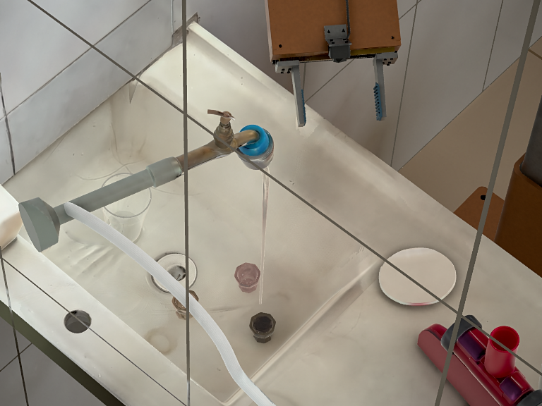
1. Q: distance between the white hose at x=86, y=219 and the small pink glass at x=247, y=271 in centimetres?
Around 50cm
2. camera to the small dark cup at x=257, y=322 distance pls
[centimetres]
Around 237cm
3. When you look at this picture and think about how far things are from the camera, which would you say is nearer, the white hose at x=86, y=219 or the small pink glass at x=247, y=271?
The white hose
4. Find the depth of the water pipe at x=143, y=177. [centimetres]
Around 203cm
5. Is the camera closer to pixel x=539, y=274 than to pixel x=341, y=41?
No
